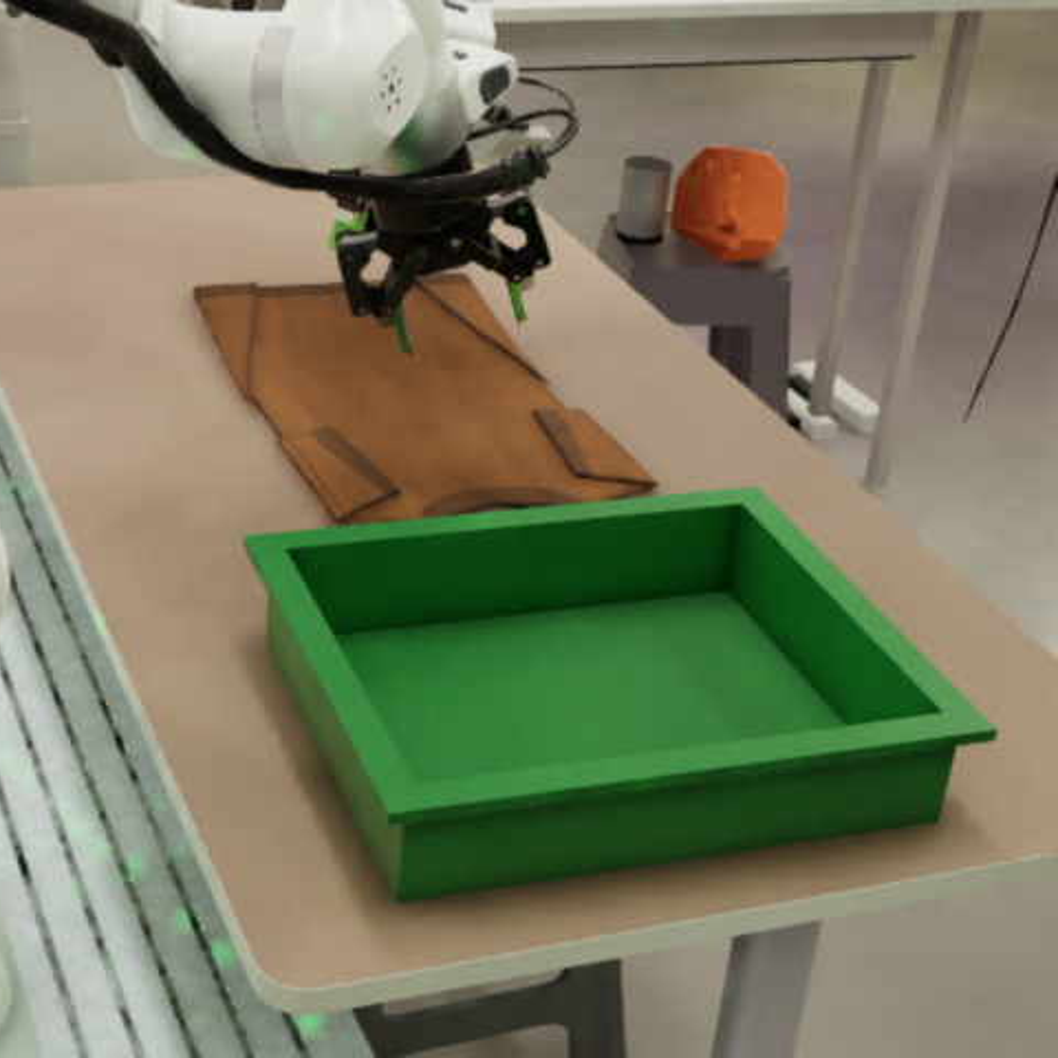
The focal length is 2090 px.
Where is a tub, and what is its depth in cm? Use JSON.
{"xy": [530, 757], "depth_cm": 125.4}
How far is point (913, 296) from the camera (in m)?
3.408
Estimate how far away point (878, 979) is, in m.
2.449
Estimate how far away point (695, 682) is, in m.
1.339
